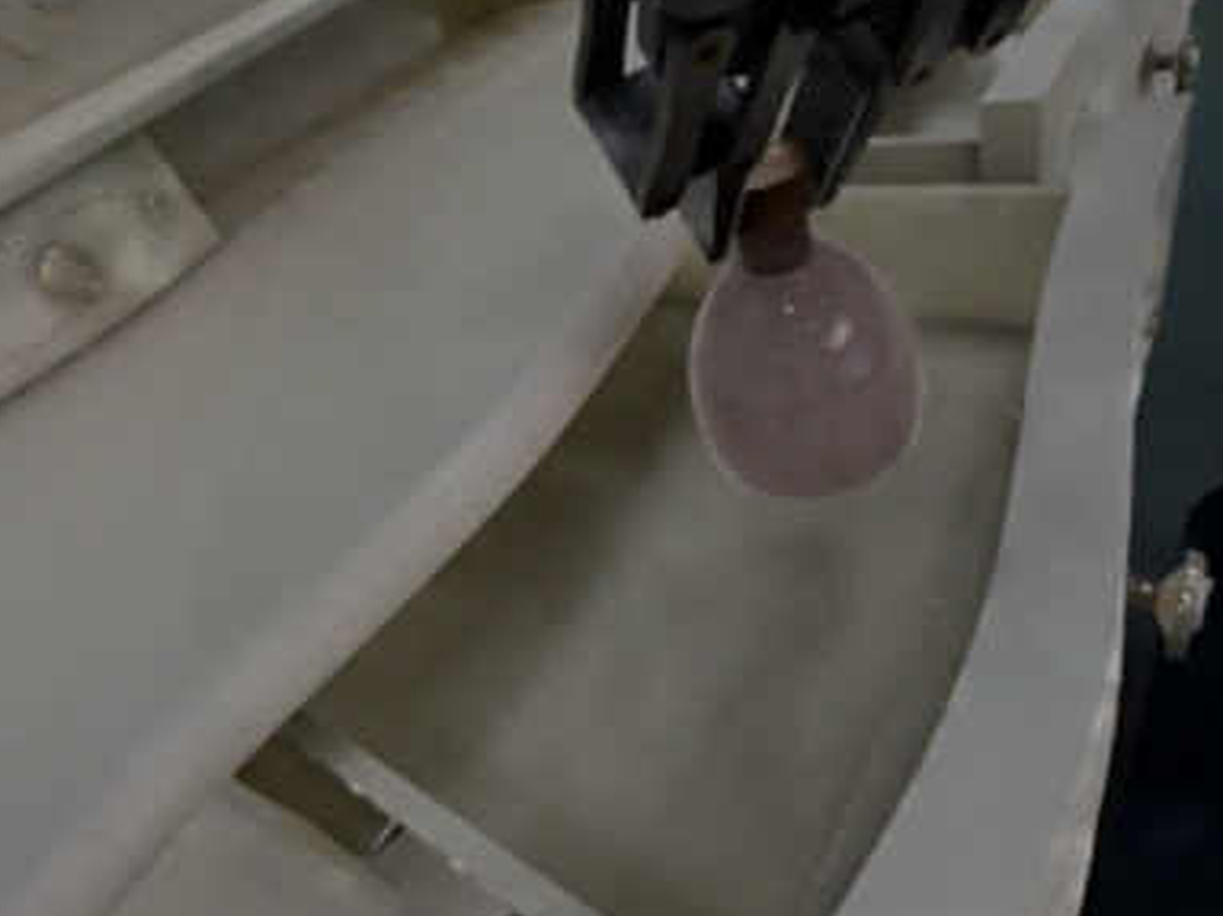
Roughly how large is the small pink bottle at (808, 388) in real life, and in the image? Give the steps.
Physical size ≈ 8.6 cm
Edges: (770, 233), (835, 495)
Size in the image = sqrt((835 - 770)^2 + (495 - 233)^2) = 270 px
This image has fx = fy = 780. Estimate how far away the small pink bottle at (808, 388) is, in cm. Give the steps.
Distance = focal length * physical size / size in the image = 780 * 8.6 / 270 = 24.8 cm
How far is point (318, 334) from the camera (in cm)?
34.7
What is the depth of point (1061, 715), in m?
0.168
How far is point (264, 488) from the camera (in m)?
0.271
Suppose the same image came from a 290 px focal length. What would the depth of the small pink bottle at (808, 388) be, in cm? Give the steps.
Distance = focal length * physical size / size in the image = 290 * 8.6 / 270 = 9.2 cm
